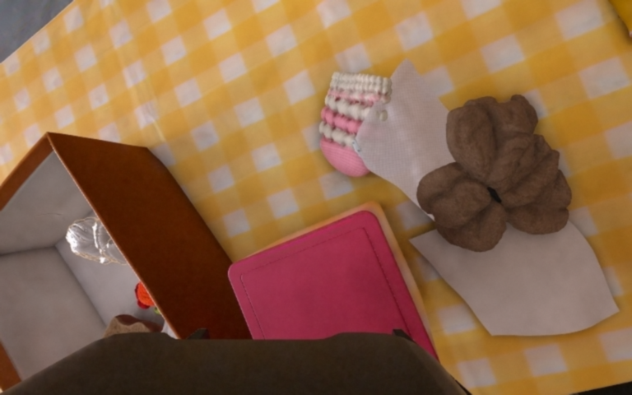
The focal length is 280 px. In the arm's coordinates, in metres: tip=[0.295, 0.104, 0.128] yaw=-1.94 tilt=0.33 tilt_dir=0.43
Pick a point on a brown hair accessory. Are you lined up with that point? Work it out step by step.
Brown hair accessory: at (491, 151)
Where the gripper would land: (325, 292)
Gap right in the image ≈ 0.118 m
Gap up in the image ≈ 0.097 m
Image right, in the arm's axes = (cos(yaw), sin(yaw)) = (cos(-1.94), sin(-1.94)) = (-0.361, -0.933)
Image up, in the arm's axes = (-sin(yaw), cos(yaw)) = (0.933, -0.361)
Move = gap right × image right + gap up × image up = 0.118 × (-0.361, -0.933) + 0.097 × (0.933, -0.361) = (0.048, -0.145) m
Goal = tip + move = (0.295, 0.104) + (0.048, -0.145) = (0.343, -0.041) m
Length of the move = √(0.048² + (-0.145)²) = 0.153 m
Lined up (within 0.02 m)? 0.153 ≥ 0.02, so no
